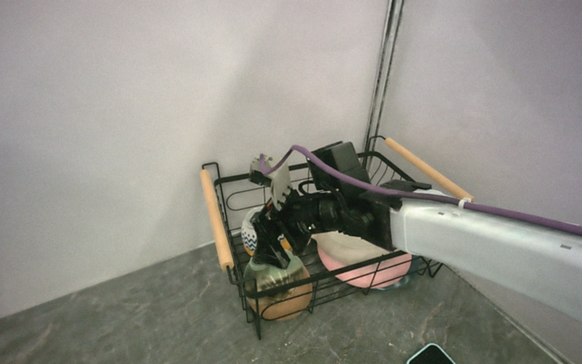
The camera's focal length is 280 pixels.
**Question:** What's the camera depth reading for the blue plate at [394, 286]?
**Answer:** About 55.8 centimeters from the camera.

**Question:** camera to the black wire basket at [216, 216] distance pls
**Answer:** About 47.1 centimeters from the camera.

**Question:** How far is the spot at [107, 309] away from the black wire basket at [216, 216]?
**Answer:** Estimated: 30.7 centimeters.

**Question:** So how far away from us is the spot at [328, 206] in this picture?
**Answer:** Its depth is about 39.0 centimeters.

**Question:** At what distance from the camera does the spot at [459, 318] appear?
**Answer:** Around 54.4 centimeters.

**Question:** How far does the camera sit from the spot at [403, 197]?
**Answer:** The camera is 29.1 centimeters from the spot at [403, 197].

**Question:** Is the spot at [407, 197] further away from the camera than the spot at [517, 344]? Reply YES or NO.
**Answer:** NO

